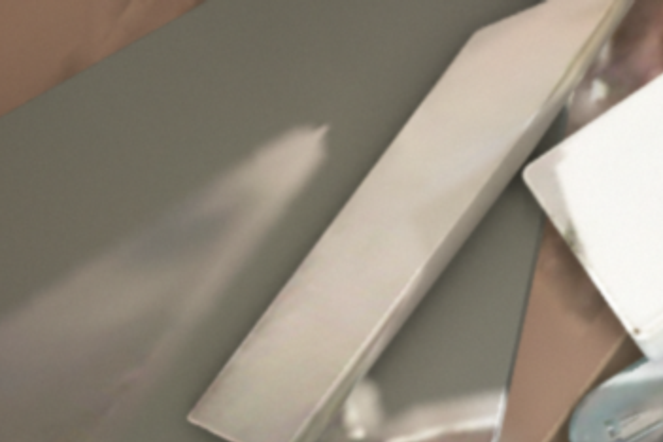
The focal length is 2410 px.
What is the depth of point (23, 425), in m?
1.132
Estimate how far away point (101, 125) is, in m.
1.153
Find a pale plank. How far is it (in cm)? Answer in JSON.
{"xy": [459, 152], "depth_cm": 109.0}
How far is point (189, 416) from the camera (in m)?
1.090
